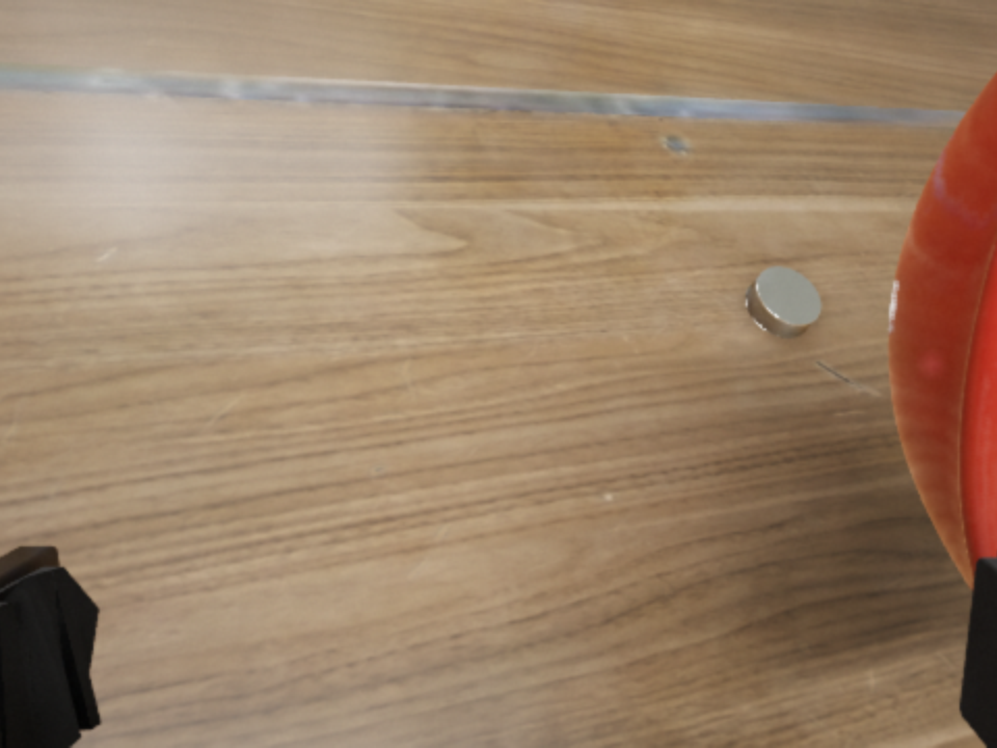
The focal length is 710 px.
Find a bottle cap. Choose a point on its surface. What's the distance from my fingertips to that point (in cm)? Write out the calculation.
Where the fingertips would meet: pixel (528, 635), depth ≈ 7.8 cm
Bottle cap: pixel (775, 296), depth ≈ 37.0 cm
Forward = object depth − fingertip depth = 37.0 − 7.8 = 29.2 cm
Right of the fingertips ≈ 11.1 cm
Down from the fingertips ≈ -6.9 cm
Straight-line distance = √(forward² + right² + down²) = √(29.2² + 11.1² + (-6.9)²) = 32.0 cm
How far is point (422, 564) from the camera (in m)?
0.268
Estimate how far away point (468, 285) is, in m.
0.337
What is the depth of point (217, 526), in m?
0.255
